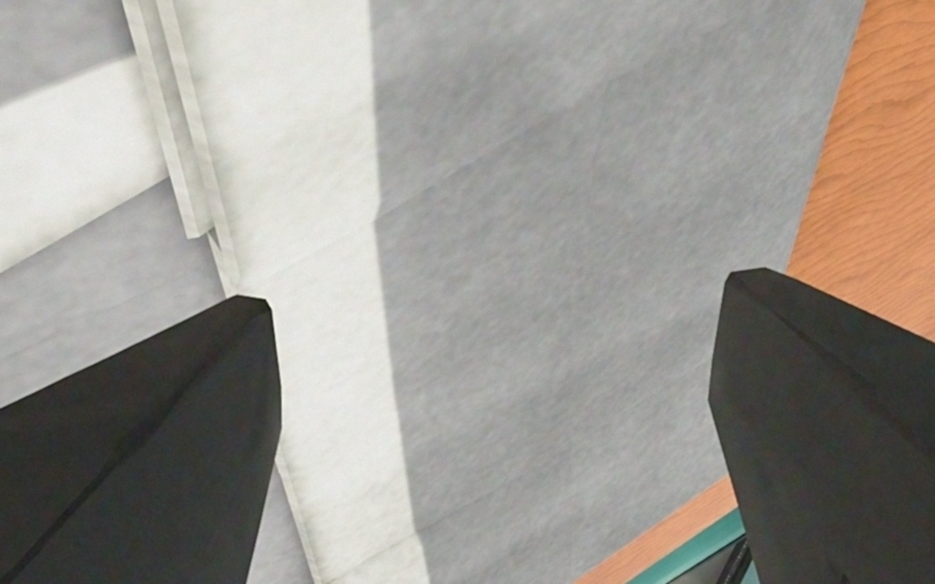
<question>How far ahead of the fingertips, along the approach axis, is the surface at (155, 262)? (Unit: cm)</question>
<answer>7.7 cm forward.</answer>
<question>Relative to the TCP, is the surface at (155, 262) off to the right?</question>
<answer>No</answer>
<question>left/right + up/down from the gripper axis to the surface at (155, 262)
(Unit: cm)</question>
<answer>The alignment correction needed for the surface at (155, 262) in the gripper frame is 5.2 cm to the left and 2.5 cm down.</answer>
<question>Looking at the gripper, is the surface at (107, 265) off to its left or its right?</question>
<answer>My answer: left.</answer>
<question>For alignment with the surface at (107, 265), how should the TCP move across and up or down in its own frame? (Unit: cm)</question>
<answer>The sideways and vertical offset from the gripper's axis to the surface at (107, 265) is 5.8 cm to the left and 2.4 cm down.</answer>
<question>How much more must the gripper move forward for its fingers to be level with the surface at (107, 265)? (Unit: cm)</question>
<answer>Approx. 7.2 cm.</answer>
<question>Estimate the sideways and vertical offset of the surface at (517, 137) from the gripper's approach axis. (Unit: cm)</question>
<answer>Move the gripper 0.7 cm to the right and 1.5 cm down.</answer>
